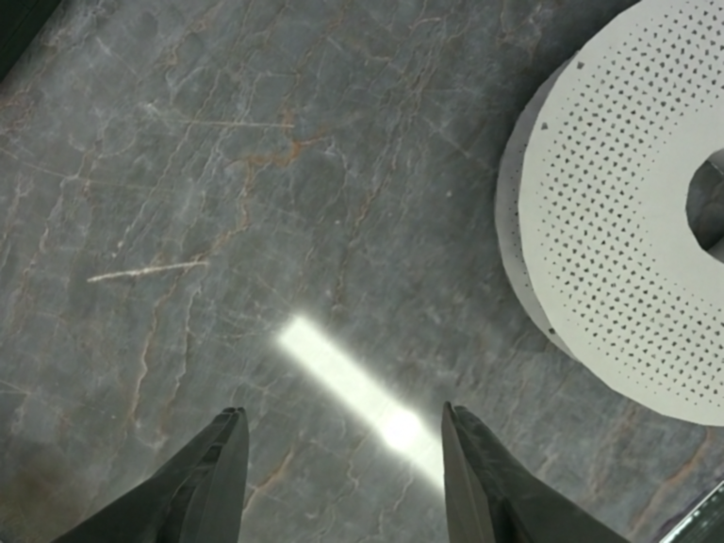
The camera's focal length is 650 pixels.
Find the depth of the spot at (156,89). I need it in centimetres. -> 35.7 cm
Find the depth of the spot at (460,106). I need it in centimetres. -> 35.2 cm
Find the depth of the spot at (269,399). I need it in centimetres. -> 36.9 cm
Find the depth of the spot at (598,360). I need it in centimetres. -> 29.5 cm
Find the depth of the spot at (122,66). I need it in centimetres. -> 35.6 cm
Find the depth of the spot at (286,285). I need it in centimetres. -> 36.3 cm
